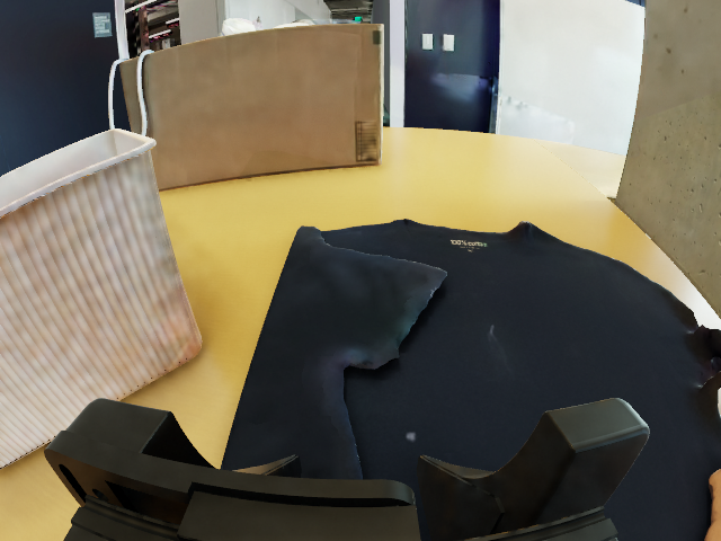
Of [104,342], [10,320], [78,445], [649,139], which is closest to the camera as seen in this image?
[78,445]

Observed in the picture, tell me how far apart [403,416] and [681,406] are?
222 mm

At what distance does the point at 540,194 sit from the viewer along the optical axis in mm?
519

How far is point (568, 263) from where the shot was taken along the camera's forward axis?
33.6 centimetres

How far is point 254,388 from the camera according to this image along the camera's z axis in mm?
208

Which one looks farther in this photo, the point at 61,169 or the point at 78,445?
the point at 61,169

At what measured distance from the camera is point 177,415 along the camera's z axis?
199 mm

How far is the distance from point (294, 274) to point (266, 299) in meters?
0.035

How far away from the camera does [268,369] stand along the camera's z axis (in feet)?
0.726

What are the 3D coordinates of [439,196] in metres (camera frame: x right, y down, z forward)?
(0.119, -0.110, 0.499)

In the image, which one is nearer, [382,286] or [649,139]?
[382,286]

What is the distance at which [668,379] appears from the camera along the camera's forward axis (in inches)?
7.56

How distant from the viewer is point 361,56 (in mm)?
508

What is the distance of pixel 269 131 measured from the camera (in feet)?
1.822

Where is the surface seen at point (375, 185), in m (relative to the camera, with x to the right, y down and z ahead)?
(0.024, -0.136, 0.541)

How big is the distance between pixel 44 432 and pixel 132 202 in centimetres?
18.2

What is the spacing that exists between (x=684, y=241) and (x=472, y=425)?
0.415 meters
